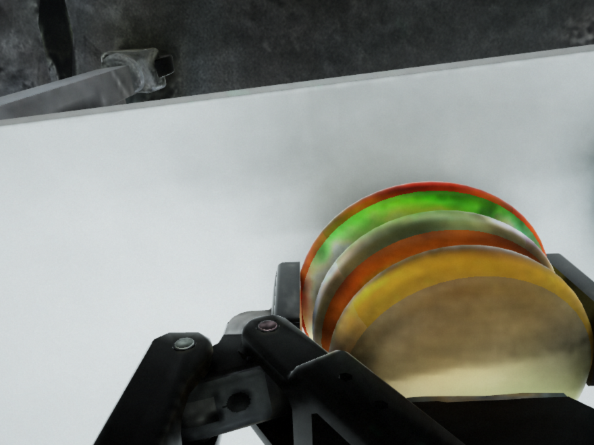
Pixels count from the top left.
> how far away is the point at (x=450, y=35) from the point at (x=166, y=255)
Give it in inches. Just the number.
33.3
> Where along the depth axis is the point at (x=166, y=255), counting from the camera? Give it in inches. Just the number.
7.8
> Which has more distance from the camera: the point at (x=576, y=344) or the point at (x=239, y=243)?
point at (x=239, y=243)
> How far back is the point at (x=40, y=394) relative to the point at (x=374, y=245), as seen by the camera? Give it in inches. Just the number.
3.6
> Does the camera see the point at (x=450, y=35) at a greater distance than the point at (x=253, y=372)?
Yep.
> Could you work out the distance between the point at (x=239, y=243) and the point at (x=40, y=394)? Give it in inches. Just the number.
4.5
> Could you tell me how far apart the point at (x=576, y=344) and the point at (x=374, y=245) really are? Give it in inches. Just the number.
2.0
